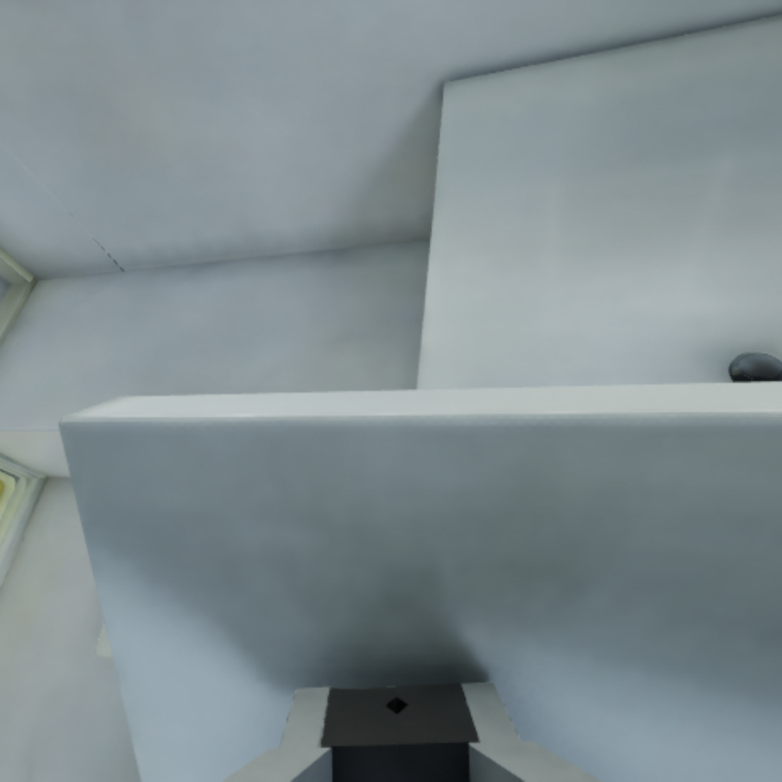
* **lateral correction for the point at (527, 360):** Right
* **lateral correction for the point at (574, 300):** Right
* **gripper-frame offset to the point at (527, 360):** Right 0.100m; up 0.087m; forward 0.275m
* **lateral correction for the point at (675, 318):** Right
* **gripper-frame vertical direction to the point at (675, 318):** Up
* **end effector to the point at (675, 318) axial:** 0.260m
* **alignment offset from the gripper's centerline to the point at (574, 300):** Right 0.136m; up 0.130m
